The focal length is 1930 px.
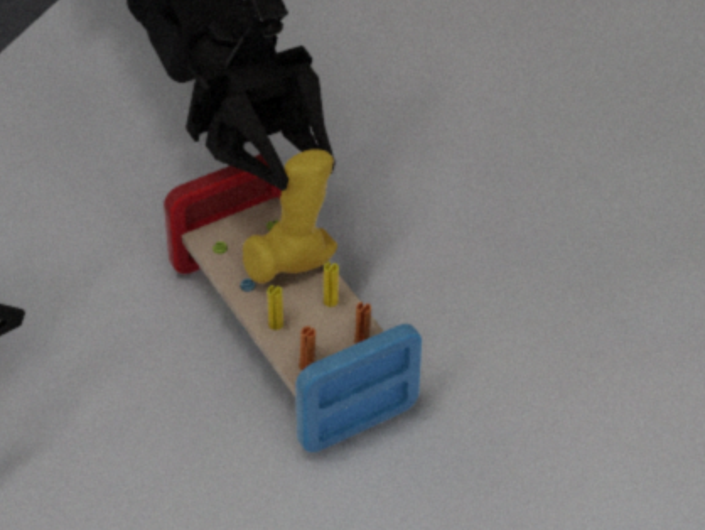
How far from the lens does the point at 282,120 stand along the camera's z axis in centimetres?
157.6

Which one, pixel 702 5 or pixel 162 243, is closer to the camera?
pixel 162 243

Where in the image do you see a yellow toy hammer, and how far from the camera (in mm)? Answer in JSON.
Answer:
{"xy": [302, 210], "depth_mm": 1521}

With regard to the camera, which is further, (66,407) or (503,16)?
(503,16)

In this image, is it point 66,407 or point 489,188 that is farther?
point 489,188

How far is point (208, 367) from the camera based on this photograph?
1.574m

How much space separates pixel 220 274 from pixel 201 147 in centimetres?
21.2

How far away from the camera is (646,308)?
5.320 ft

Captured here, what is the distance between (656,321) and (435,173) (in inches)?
9.94

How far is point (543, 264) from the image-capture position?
65.15 inches

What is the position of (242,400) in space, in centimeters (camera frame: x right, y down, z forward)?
(-8.9, 10.9, 155.0)

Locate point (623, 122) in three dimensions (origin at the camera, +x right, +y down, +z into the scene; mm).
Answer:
(251, -132, 1778)

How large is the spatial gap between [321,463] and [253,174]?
234 millimetres

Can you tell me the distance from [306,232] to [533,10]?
18.30 inches

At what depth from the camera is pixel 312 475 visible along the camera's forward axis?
1500 mm

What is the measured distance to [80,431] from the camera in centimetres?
152.8

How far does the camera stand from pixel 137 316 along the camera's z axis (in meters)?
1.610

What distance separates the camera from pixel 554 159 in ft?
5.719
